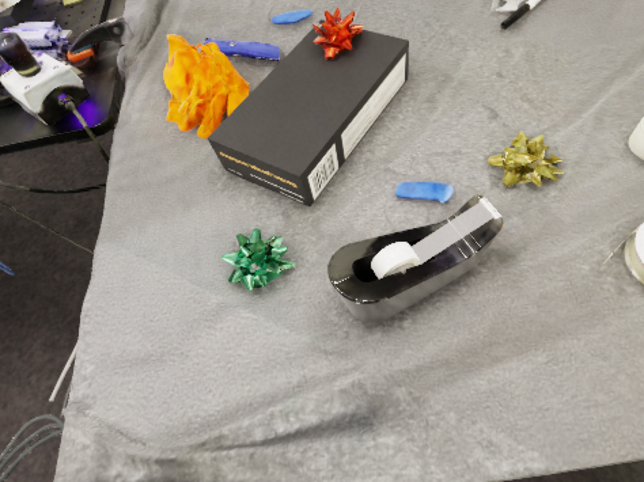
What's the distance to the black box @ x=315, y=116 from the camera position in centimetres? Format: JSON Answer: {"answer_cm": 46.4}
Quick one: depth of the orange glove @ x=190, y=105 in centimetres? Format: JSON Answer: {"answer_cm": 56.8}
Pick the farther one: the spot at pixel x=378, y=109 or the spot at pixel x=84, y=7. Format: JSON Answer: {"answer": "spot at pixel x=84, y=7"}
Camera-to-black tape dispenser @ x=472, y=224 range in centimetres? Format: JSON Answer: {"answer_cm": 35.1}
How far from the camera would you say the green bow @ x=256, y=268 is in centimetres? Format: JSON Answer: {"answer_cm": 39.9}
Please verify whether the lens is less than 20 centimeters from the spot at pixel x=139, y=246. Format: JSON Answer: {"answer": false}
Identify the one closer to the camera: the spot at pixel x=438, y=86 or the spot at pixel x=154, y=435. Format: JSON Answer: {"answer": "spot at pixel x=154, y=435"}
